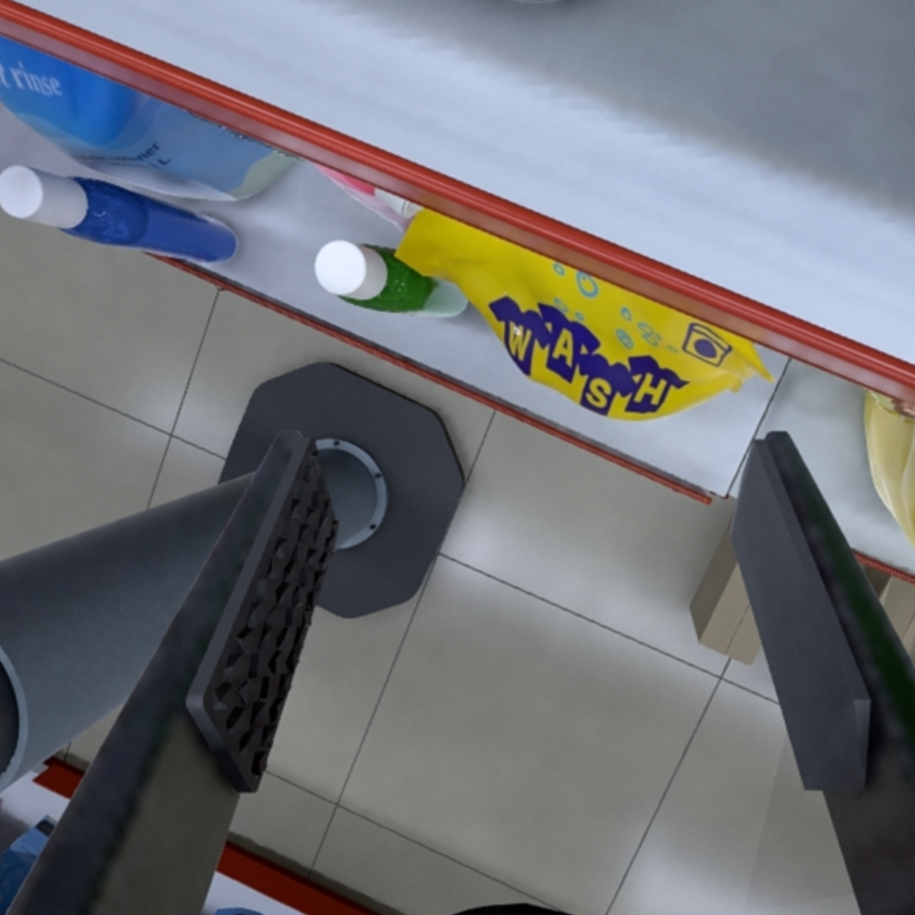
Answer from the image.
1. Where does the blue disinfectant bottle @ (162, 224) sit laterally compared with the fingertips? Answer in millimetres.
left by 254 millimetres
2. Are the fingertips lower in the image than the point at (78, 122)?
yes
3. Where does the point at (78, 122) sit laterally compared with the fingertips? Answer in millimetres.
left by 264 millimetres
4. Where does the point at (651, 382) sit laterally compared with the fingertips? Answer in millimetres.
right by 59 millimetres
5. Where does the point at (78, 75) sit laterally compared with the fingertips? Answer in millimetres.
left by 246 millimetres
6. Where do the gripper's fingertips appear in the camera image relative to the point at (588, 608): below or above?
above
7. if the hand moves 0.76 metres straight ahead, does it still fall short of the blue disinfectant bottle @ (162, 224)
no
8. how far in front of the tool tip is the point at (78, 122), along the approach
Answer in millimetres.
~319 millimetres
